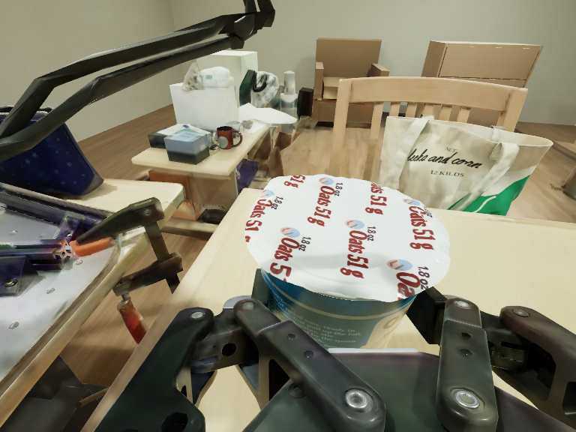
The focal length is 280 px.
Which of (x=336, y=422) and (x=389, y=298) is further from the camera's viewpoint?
(x=389, y=298)

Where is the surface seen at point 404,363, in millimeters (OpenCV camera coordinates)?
(35, 44, 85)

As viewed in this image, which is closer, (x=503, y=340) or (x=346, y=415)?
(x=346, y=415)

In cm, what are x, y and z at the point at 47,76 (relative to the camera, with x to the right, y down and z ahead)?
(-6.2, -3.6, 7.3)

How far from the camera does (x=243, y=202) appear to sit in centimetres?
42.4

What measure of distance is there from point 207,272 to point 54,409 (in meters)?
0.705

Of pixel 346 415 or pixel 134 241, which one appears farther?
pixel 134 241

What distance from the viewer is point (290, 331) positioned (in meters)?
0.088

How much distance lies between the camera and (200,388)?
9.9cm

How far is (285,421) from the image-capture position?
66 millimetres

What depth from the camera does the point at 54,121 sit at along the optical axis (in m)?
0.074

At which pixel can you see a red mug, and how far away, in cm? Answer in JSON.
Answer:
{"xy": [224, 140], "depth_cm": 140.8}

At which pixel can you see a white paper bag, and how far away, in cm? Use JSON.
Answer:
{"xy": [206, 106], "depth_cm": 163.5}

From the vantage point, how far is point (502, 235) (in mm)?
369

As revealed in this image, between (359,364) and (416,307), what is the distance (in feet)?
0.220

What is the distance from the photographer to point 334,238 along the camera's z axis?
0.438ft

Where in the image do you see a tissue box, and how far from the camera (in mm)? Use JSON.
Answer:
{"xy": [187, 145], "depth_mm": 1240}

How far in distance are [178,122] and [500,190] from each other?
65.85 inches

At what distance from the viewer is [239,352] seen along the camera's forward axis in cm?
10.8

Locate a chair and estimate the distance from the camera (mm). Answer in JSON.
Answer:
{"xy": [400, 88], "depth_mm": 780}

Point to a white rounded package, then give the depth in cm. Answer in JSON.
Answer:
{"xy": [217, 78], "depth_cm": 154.4}

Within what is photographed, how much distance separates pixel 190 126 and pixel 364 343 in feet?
5.256
